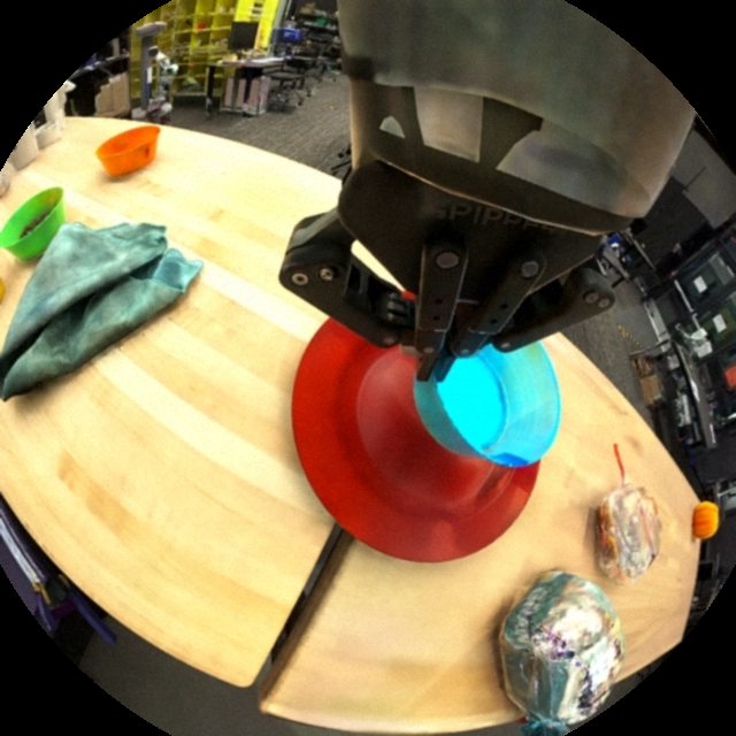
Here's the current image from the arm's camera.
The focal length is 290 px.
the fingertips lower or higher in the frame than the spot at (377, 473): Higher.
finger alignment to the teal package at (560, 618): 13 cm right, 21 cm down.
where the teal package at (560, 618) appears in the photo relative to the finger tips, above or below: Below.
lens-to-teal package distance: 14 cm.
